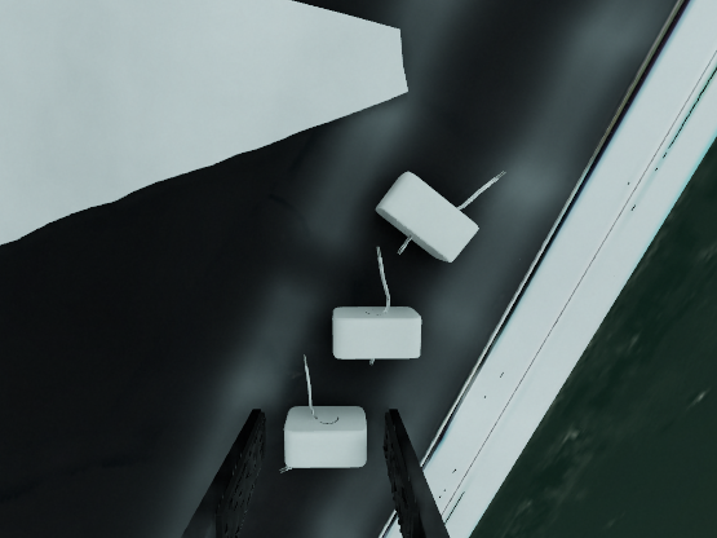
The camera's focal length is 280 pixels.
What is the depth value of the white belt rail near column 544, row 294 (cm)? Roughly is fine. Answer: 14 centimeters
Does the gap between the lens and the white block near column 337, row 435 exceed 30 centimeters? Answer: No
Camera distance of the surface at column 619, row 453 (cm)? Roughly is fine. Answer: 16 centimeters
is the camera less than 19 centimeters away from the surface at column 279, row 100 Answer: Yes
the camera and the surface at column 296, row 406 more than 30 centimeters apart? Answer: No
Find the distance between the white belt rail near column 544, row 294 and the surface at column 619, row 453. Use cm. Roughly is fine. Answer: 10 centimeters
Depth reading at the surface at column 350, row 119 (cm)? Roughly is fine. Answer: 13 centimeters
Estimate depth: the surface at column 476, row 65. Use cm. Roughly is fine. Answer: 13 centimeters
